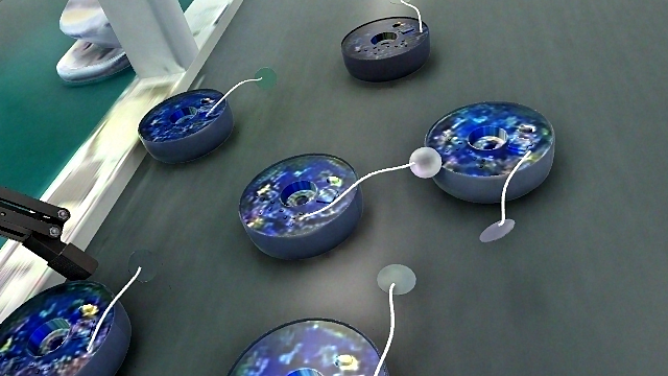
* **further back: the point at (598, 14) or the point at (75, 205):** point at (598, 14)
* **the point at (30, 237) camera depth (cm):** 25.8
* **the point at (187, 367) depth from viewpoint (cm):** 24.3
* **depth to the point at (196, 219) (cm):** 32.0
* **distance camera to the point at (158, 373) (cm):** 24.4
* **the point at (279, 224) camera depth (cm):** 27.0
